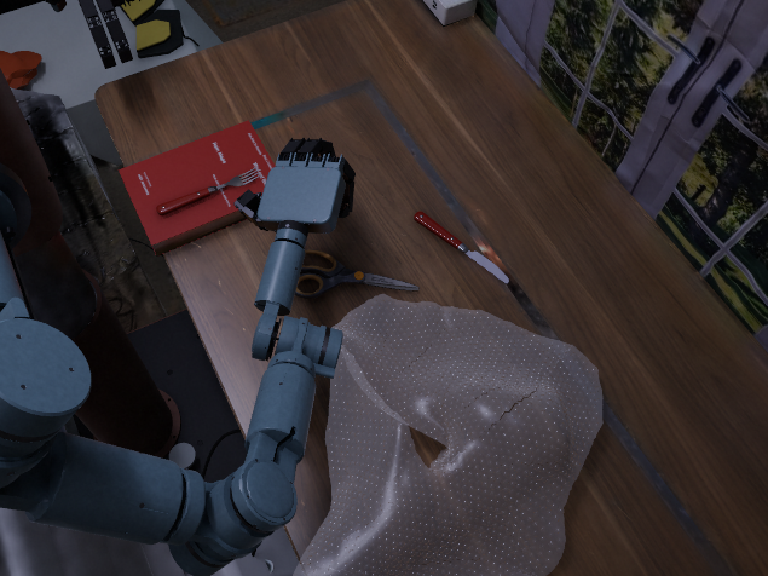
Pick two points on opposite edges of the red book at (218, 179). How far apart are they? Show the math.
Actual span: about 23.5 cm
Opposite edges: (138, 213), (270, 158)
Span in pixels = sqrt((270 - 138)^2 + (213 - 158)^2) = 143 px
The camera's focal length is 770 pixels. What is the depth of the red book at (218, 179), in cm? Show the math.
Distance = focal length * actual span / span in pixels = 770 * 23.5 / 143 = 126.5 cm
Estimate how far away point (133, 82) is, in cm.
143.8
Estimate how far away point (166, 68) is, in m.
1.46
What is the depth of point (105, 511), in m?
0.70
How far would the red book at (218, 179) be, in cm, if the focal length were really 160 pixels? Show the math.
Distance = focal length * actual span / span in pixels = 160 * 23.5 / 143 = 26.3 cm
